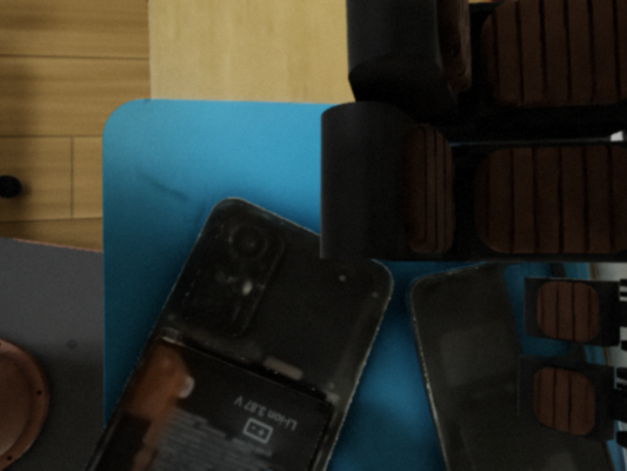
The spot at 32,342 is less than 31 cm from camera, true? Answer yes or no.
no

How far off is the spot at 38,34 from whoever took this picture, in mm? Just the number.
885

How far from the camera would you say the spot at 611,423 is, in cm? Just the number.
11.0

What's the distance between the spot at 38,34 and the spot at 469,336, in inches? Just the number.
44.4

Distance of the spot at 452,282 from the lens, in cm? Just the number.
15.5

